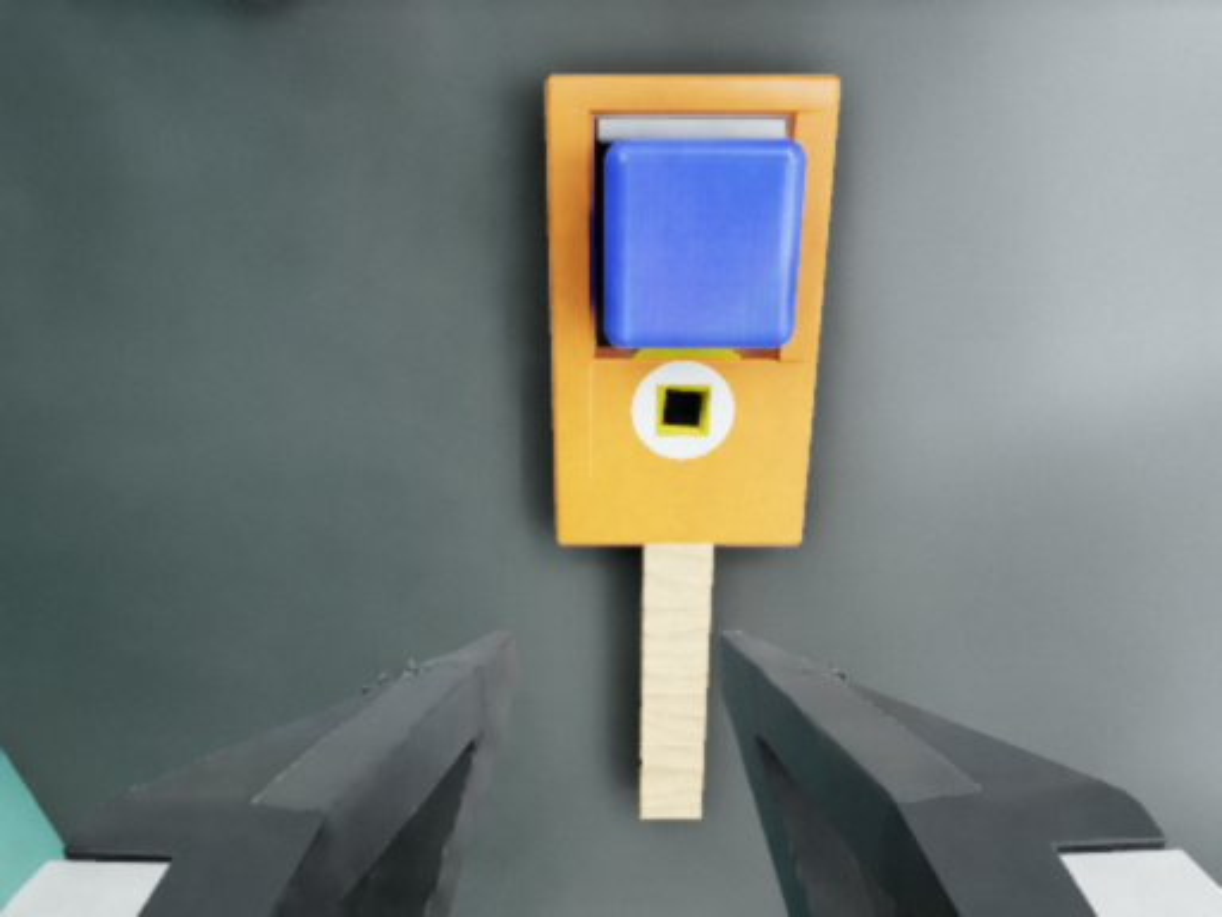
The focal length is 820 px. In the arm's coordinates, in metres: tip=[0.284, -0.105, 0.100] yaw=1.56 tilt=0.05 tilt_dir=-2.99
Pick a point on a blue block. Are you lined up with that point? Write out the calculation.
Blue block: at (741, 213)
Spot straight below the gripper: (614, 525)
Error right in the picture ≈ 0.025 m
Error up in the picture ≈ 0.079 m
Picture right, in the arm's axes = (cos(yaw), sin(yaw)) = (cos(1.56), sin(1.56)) = (0.011, 1.000)
Picture up, in the arm's axes = (-sin(yaw), cos(yaw)) = (-1.000, 0.011)
Move = error right × picture right + error up × picture up = 0.025 × (0.011, 1.000) + 0.079 × (-1.000, 0.011) = (-0.079, 0.026) m
Goal = tip + move = (0.284, -0.105) + (-0.079, 0.026) = (0.205, -0.079) m
Length of the move = √((-0.079)² + 0.026²) = 0.083 m
Lined up (within 0.02 m)? 0.083 ≥ 0.02, so no
